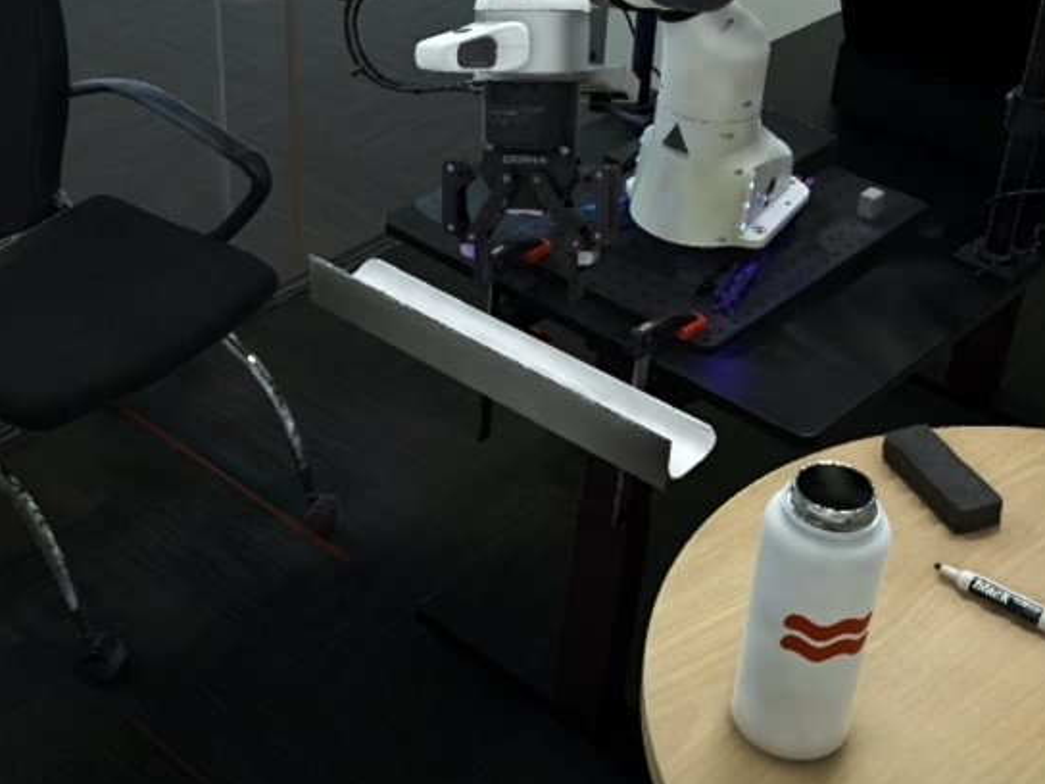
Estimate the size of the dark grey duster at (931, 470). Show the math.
Physical size ≈ 13.0 cm
Edges: (893, 432), (989, 528)
Apparent size = √((989 − 893)² + (528 − 432)²) = 136 px
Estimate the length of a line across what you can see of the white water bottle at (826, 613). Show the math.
Physical size ≈ 8.8 cm
Edges: (749, 598), (872, 622)
Apparent size = √((872 − 749)² + (622 − 598)²) = 125 px
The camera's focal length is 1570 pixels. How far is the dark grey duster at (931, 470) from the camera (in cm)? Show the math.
Depth = focal length × physical size / apparent size = 1570 × 13.0 / 136 = 150.1 cm
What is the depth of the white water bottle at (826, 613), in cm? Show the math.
Depth = focal length × physical size / apparent size = 1570 × 8.8 / 125 = 110.5 cm
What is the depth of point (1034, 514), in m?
1.445
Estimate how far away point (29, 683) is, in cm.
215.0
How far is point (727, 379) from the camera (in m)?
1.591
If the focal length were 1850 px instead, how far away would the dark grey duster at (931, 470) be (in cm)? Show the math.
Depth = focal length × physical size / apparent size = 1850 × 13.0 / 136 = 176.8 cm
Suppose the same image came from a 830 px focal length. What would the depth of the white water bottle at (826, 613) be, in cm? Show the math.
Depth = focal length × physical size / apparent size = 830 × 8.8 / 125 = 58.4 cm
